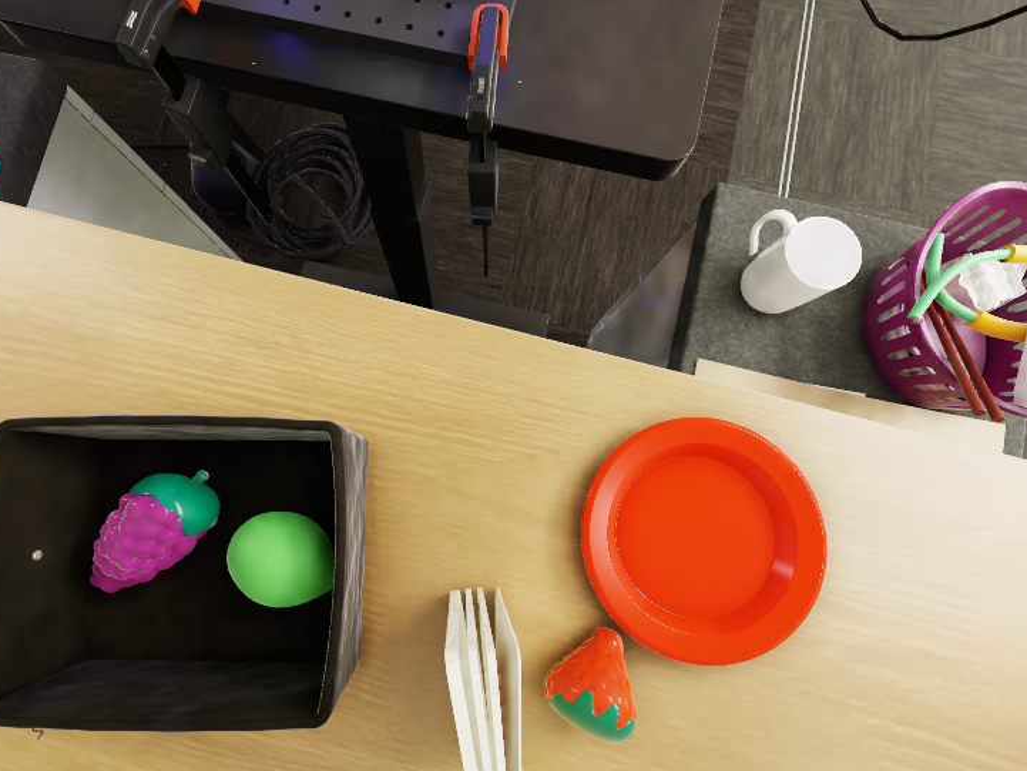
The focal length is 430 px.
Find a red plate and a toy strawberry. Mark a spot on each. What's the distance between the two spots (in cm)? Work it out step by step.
Red plate: pixel (704, 512), depth ~ 25.6 cm
Toy strawberry: pixel (597, 677), depth ~ 21.5 cm
Difference across the image ~ 10.7 cm
Depth difference = 25.6 - 21.5 = 4.1 cm
Straight-line distance = sqrt(difference across the image**2 + depth difference**2) = sqrt(10.7**2 + 4.1**2) = 11.5 cm
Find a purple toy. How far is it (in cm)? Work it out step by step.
Pixel: (130, 535)
Opposite edges: (91, 582), (209, 476)
Apparent size = sqrt((209 - 91)**2 + (582 - 476)**2) = 159 px
Physical size ~ 8.2 cm
Depth = focal length * physical size / apparent size = 430 * 8.2 / 159 = 22.2 cm
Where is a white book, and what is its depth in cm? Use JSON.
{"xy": [500, 761], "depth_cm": 15.0}
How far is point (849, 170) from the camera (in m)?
1.11
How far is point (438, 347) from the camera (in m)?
0.27
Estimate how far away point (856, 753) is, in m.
0.24
